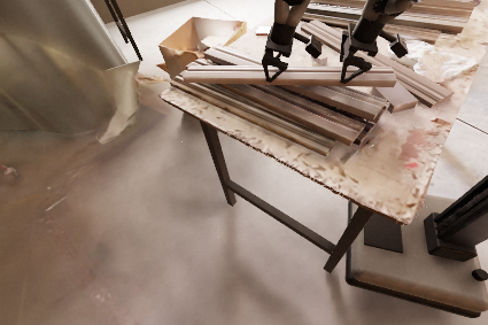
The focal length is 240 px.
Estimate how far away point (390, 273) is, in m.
0.97
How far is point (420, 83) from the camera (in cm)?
68.4
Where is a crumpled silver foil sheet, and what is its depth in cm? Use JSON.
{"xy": [431, 59], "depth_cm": 75.5}
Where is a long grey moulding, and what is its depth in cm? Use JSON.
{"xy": [440, 26], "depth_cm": 82.3}
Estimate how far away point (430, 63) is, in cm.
74.1
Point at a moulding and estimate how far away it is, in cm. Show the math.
Position in the image: (379, 78)
Opposite edges: (183, 75), (395, 77)
Apparent size = sqrt((395 - 183)^2 + (77 - 75)^2) = 212 px
Actual size: about 58.8 cm
Depth = focal length * actual size / apparent size = 240 * 58.8 / 212 = 66.6 cm
